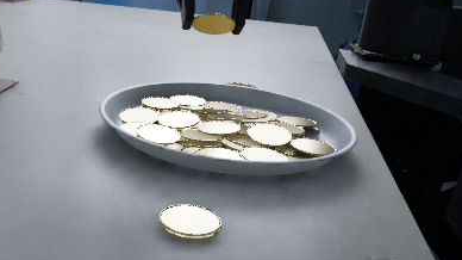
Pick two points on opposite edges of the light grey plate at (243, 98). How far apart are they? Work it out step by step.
Real size ≈ 18.9 cm
Opposite edges: (100, 114), (356, 143)
Size in the image = √((356 − 100)² + (143 − 114)²) = 258 px
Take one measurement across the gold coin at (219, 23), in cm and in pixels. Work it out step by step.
Real size ≈ 3.2 cm
Opposite edges: (192, 23), (235, 23)
Size in the image = 235 − 192 = 43 px
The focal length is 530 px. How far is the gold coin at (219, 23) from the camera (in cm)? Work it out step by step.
Distance = focal length × real size / size in the image = 530 × 3.2 / 43 = 39.4 cm
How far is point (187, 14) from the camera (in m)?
0.396
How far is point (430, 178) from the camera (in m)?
0.670
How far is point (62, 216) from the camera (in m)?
0.285
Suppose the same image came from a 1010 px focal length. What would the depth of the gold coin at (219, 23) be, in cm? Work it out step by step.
Distance = focal length × real size / size in the image = 1010 × 3.2 / 43 = 75.2 cm
